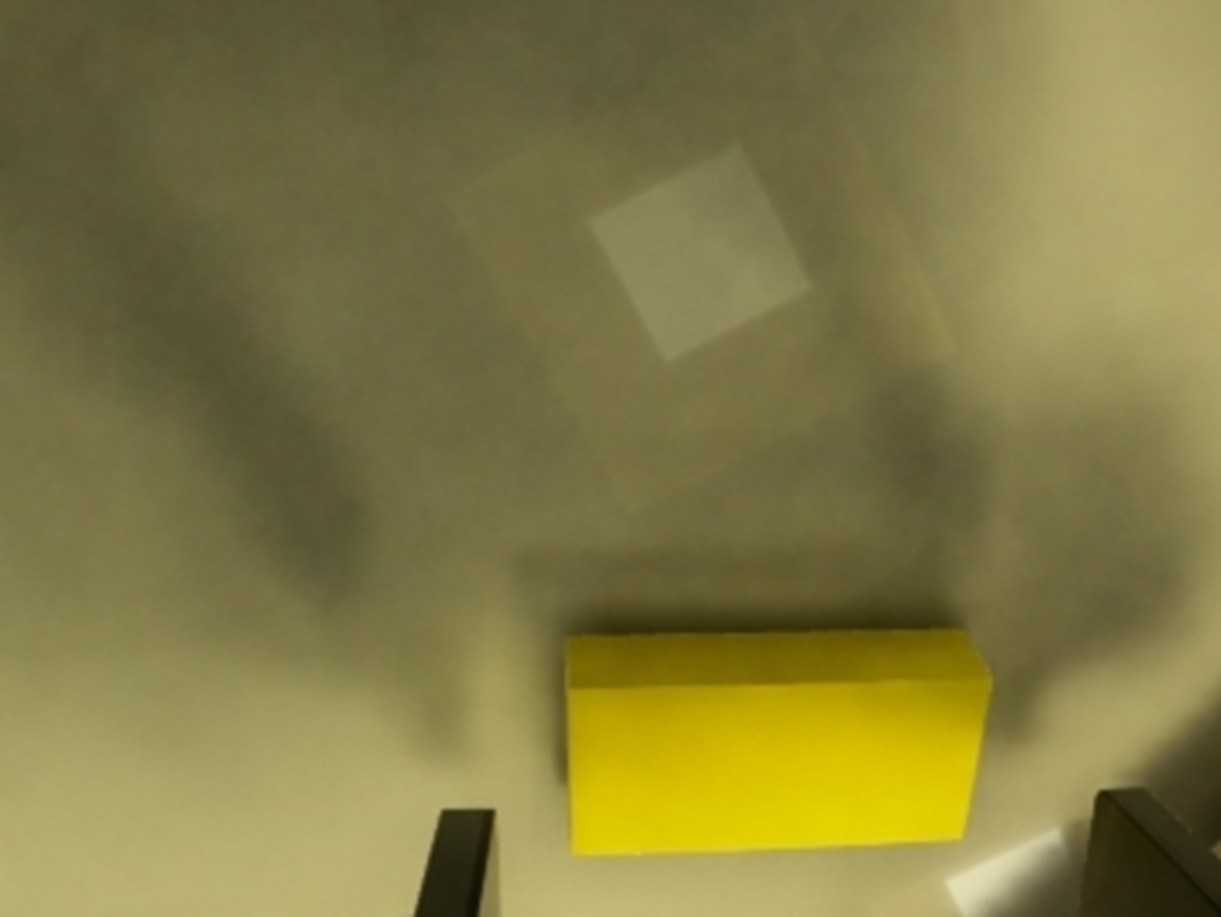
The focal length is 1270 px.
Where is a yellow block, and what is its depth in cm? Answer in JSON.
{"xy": [670, 726], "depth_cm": 17.1}
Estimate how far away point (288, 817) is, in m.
0.194
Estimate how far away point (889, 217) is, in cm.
15.6
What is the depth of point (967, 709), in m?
0.173
